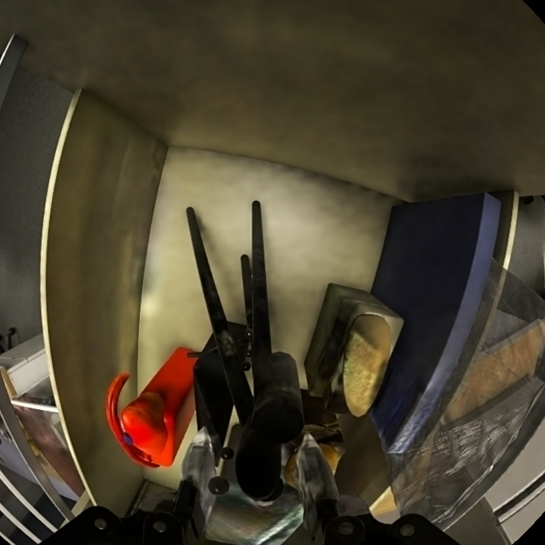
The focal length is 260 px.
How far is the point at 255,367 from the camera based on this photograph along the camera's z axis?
0.394 ft

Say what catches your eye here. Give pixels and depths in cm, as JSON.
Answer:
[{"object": "small black tripod", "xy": [272, 392], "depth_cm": 10.2}]

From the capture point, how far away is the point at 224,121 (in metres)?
0.18

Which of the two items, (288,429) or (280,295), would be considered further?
(280,295)

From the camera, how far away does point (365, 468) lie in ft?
0.71

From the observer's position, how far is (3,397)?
0.08 meters

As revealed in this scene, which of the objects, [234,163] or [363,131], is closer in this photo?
[363,131]

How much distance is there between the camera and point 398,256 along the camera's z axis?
0.25 meters

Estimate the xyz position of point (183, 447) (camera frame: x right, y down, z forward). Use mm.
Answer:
(-153, 311, 362)

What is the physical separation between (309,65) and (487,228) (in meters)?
0.15

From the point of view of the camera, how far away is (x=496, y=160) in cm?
10.2

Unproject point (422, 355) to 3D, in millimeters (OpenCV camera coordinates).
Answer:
(118, 65, 172)

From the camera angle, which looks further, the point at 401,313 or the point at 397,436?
the point at 401,313

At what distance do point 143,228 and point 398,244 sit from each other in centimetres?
29.3

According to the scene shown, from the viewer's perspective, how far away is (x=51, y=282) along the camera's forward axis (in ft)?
0.47

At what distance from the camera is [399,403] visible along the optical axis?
0.18 meters

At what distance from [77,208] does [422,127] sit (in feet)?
0.79

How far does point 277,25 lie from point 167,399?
0.917ft
